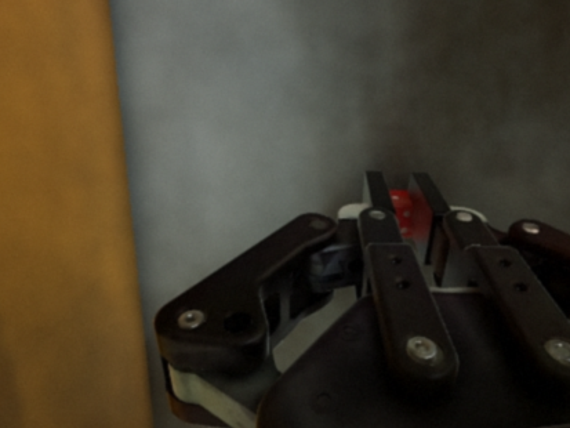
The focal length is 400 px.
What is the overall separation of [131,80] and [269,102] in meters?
0.059

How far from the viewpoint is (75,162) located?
15.4 cm

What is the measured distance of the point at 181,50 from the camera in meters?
0.173

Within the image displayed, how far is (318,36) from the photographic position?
166 mm

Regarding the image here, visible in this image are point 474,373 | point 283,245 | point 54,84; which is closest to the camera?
point 474,373

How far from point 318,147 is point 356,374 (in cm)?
12.4

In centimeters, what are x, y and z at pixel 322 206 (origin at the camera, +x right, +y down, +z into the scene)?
(1.9, -0.4, 19.1)

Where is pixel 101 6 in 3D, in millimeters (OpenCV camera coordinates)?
(-71, -82, 165)

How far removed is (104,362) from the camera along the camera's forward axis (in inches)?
7.21

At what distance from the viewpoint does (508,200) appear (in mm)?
182

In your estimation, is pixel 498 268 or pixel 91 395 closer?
pixel 498 268

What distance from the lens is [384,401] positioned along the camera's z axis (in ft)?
0.224

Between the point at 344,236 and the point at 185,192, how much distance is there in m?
0.099

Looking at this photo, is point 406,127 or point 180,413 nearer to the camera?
point 180,413

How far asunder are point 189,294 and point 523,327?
0.068 meters

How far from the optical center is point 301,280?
125 mm

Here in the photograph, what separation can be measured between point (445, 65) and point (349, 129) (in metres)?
0.049

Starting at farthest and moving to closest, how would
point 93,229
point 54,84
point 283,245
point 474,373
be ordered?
1. point 93,229
2. point 54,84
3. point 283,245
4. point 474,373

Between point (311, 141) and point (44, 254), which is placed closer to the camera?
point (44, 254)

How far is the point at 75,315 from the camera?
160mm

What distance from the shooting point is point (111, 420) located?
192 mm

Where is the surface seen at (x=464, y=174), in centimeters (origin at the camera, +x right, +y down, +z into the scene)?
(8.4, -1.9, 17.9)

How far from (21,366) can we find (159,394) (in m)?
0.115
